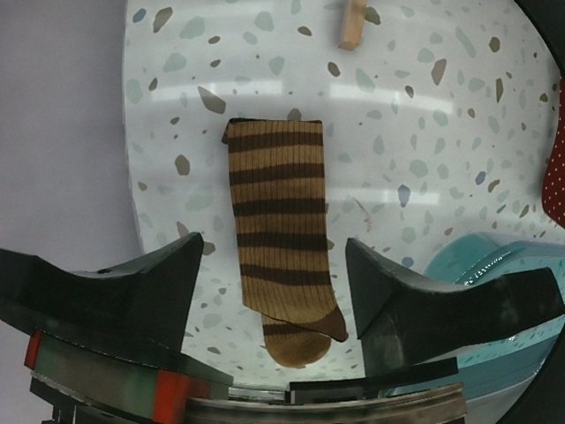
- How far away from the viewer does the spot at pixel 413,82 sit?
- 182 millimeters or so.
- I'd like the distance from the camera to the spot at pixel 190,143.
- Somewhere near 209 millimeters.
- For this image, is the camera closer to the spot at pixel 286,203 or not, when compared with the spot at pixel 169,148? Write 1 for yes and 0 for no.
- 1
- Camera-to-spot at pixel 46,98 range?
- 130 millimeters from the camera.
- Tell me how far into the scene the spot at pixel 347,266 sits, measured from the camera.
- Around 147 millimeters.
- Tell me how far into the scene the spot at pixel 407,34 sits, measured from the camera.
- The camera is 166 millimeters from the spot at pixel 407,34.
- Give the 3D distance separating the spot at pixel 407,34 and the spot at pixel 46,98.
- Approximately 289 millimeters.
